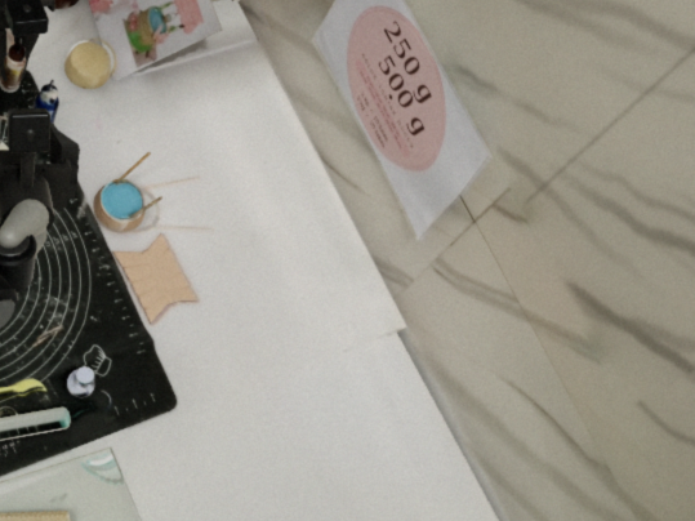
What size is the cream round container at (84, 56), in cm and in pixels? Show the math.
True span ≈ 6.3 cm
Edges: (87, 42), (87, 88)
Span in the image = 88 − 42 = 46 px
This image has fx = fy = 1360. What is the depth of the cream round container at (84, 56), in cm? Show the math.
Depth = focal length × true span / span in the image = 1360 × 6.3 / 46 = 186.3 cm
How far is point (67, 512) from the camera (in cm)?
163.2
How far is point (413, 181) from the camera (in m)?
1.72
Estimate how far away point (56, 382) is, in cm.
170.3
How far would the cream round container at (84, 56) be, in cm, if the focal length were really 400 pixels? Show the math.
Depth = focal length × true span / span in the image = 400 × 6.3 / 46 = 54.8 cm
